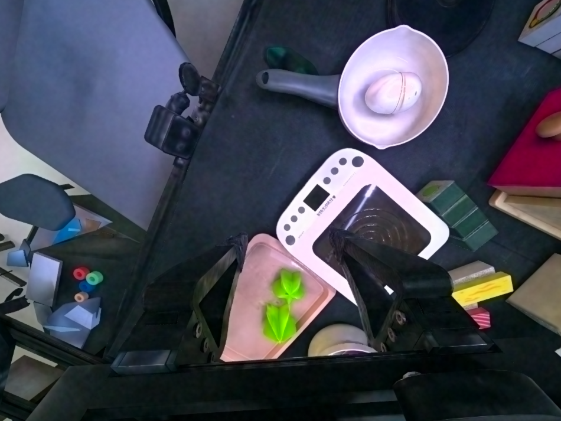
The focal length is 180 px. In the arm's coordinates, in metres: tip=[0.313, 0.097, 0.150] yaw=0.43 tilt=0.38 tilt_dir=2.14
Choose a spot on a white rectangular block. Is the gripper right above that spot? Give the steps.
White rectangular block: pixel (560, 39)
Spot straight below the gripper: (289, 212)
Gap right in the picture ≈ 0.304 m
Gap up in the picture ≈ 0.178 m
Picture right, in the arm's axes = (cos(yaw), sin(yaw)) = (cos(0.43), sin(0.43)) = (0.909, 0.417)
Picture up, in the arm's axes = (-sin(yaw), cos(yaw)) = (-0.417, 0.909)
Move = gap right * picture right + gap up * picture up = 0.304 * (0.909, 0.417) + 0.178 * (-0.417, 0.909) = (0.202, 0.289) m
New position = tip + move = (0.313, 0.097) + (0.202, 0.289) = (0.515, 0.386) m
Length of the move = sqrt(0.202^2 + 0.289^2) = 0.353 m
Lined up (within 0.02 m)? 0.353 >= 0.02, so no
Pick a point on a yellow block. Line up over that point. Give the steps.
Yellow block: pixel (464, 290)
Spot straight below the gripper: (289, 212)
Gap right in the picture ≈ 0.228 m
Gap up in the picture ≈ -0.112 m
Picture right, in the arm's axes = (cos(yaw), sin(yaw)) = (cos(0.43), sin(0.43)) = (0.909, 0.417)
Picture up, in the arm's axes = (-sin(yaw), cos(yaw)) = (-0.417, 0.909)
Move = gap right * picture right + gap up * picture up = 0.228 * (0.909, 0.417) + (-0.112) * (-0.417, 0.909) = (0.254, -0.007) m
New position = tip + move = (0.313, 0.097) + (0.254, -0.007) = (0.567, 0.090) m
Length of the move = sqrt(0.254^2 + (-0.007)^2) = 0.254 m
Already lined up (within 0.02 m)? 0.254 >= 0.02, so no
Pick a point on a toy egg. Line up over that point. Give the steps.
Toy egg: pixel (391, 97)
Spot straight below the gripper: (289, 212)
Gap right in the picture ≈ 0.116 m
Gap up in the picture ≈ 0.123 m
Picture right, in the arm's axes = (cos(yaw), sin(yaw)) = (cos(0.43), sin(0.43)) = (0.909, 0.417)
Picture up, in the arm's axes = (-sin(yaw), cos(yaw)) = (-0.417, 0.909)
Move = gap right * picture right + gap up * picture up = 0.116 * (0.909, 0.417) + 0.123 * (-0.417, 0.909) = (0.054, 0.160) m
New position = tip + move = (0.313, 0.097) + (0.054, 0.160) = (0.367, 0.257) m
Length of the move = sqrt(0.054^2 + 0.160^2) = 0.169 m
Already lined up (within 0.02 m)? 0.169 >= 0.02, so no
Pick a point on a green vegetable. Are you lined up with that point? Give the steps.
Green vegetable: pixel (289, 287)
Spot straight below the gripper: (289, 212)
Gap right in the picture ≈ -0.004 m
Gap up in the picture ≈ -0.103 m
Picture right, in the arm's axes = (cos(yaw), sin(yaw)) = (cos(0.43), sin(0.43)) = (0.909, 0.417)
Picture up, in the arm's axes = (-sin(yaw), cos(yaw)) = (-0.417, 0.909)
Move = gap right * picture right + gap up * picture up = -0.004 * (0.909, 0.417) + (-0.103) * (-0.417, 0.909) = (0.039, -0.095) m
New position = tip + move = (0.313, 0.097) + (0.039, -0.095) = (0.352, 0.002) m
Length of the move = sqrt(0.039^2 + (-0.095)^2) = 0.103 m
Lined up (within 0.02 m)? 0.103 >= 0.02, so no
